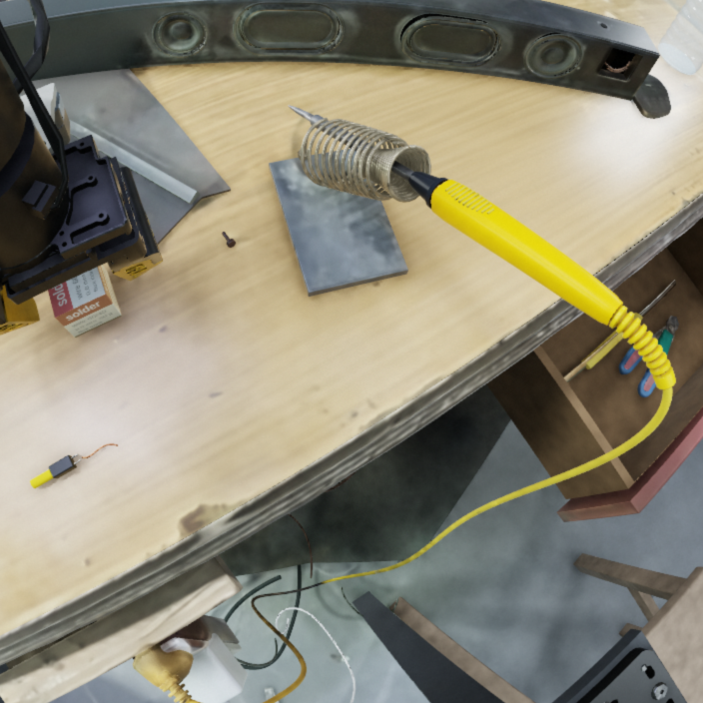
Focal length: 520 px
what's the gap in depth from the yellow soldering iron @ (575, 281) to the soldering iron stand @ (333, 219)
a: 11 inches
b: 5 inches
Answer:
b
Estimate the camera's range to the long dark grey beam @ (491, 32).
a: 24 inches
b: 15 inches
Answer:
b
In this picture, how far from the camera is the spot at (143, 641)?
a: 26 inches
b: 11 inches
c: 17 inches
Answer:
b
